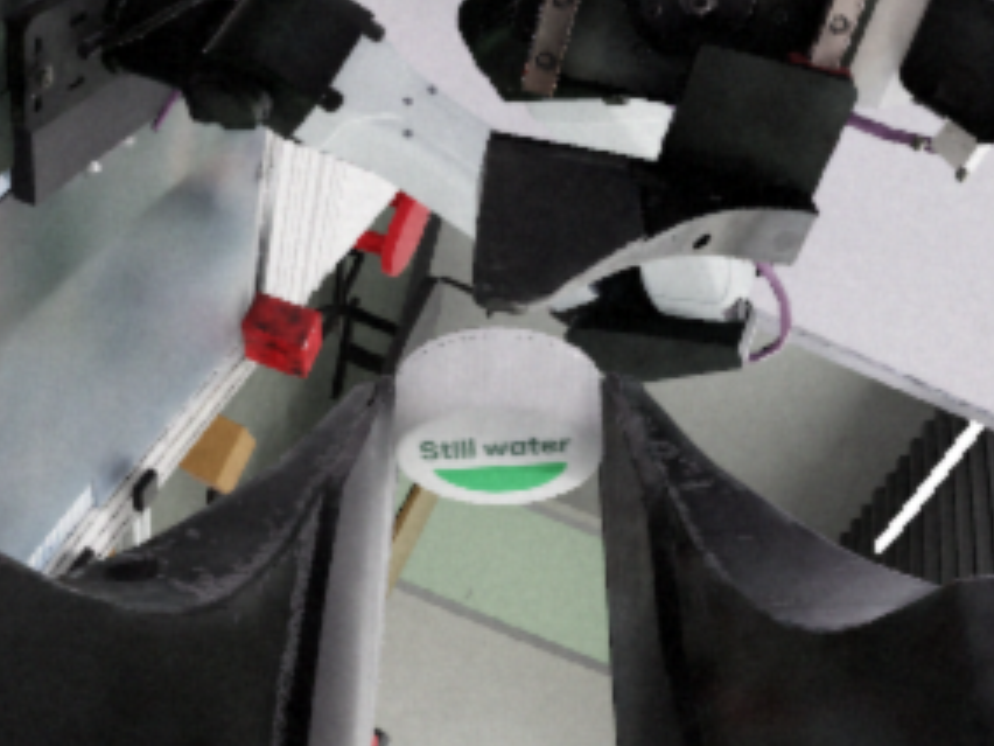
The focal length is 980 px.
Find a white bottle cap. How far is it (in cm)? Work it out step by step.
Position in the image: (449, 408)
Opposite edges: (396, 416), (601, 416)
Apparent span = 601 - 396 = 205 px
True span: about 2.9 cm
Distance from the camera = focal length * true span / apparent span = 980 * 2.9 / 205 = 13.9 cm
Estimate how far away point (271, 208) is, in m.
0.973
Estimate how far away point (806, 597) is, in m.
0.067
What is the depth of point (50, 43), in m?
0.472
